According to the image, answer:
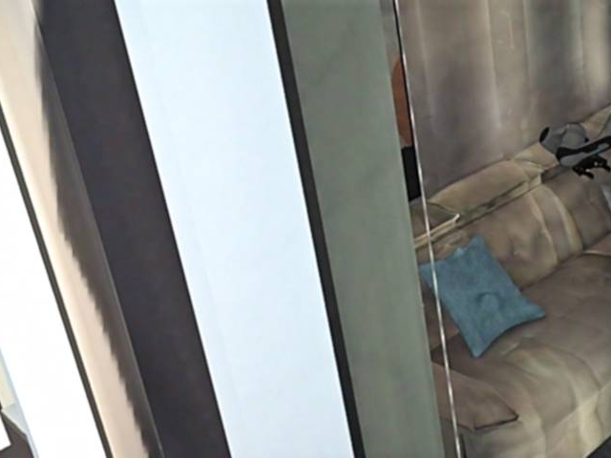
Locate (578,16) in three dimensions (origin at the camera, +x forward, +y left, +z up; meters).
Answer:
(4.196, -1.380, 1.075)

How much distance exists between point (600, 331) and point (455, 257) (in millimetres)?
618

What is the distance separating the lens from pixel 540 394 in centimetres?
286.8

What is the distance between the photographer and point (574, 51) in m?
4.23

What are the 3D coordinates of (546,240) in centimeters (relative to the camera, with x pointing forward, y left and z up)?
(374.1, -108.7, -5.4)

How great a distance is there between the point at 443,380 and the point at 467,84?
1543mm

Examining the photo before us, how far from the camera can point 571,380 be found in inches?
115.55

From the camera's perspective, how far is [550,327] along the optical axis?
3238 millimetres

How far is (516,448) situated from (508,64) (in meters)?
1.94

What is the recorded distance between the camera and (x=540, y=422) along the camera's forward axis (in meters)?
2.81

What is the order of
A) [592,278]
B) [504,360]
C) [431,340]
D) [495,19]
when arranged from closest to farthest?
[504,360] < [431,340] < [592,278] < [495,19]

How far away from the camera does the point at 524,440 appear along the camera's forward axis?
275.6 centimetres

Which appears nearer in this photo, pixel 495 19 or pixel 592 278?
pixel 592 278

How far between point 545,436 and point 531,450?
0.07 meters

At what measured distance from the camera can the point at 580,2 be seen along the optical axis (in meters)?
4.19

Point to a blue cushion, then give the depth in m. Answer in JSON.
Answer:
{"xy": [462, 287], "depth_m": 3.239}

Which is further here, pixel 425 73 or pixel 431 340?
pixel 425 73

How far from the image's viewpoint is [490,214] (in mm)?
3695
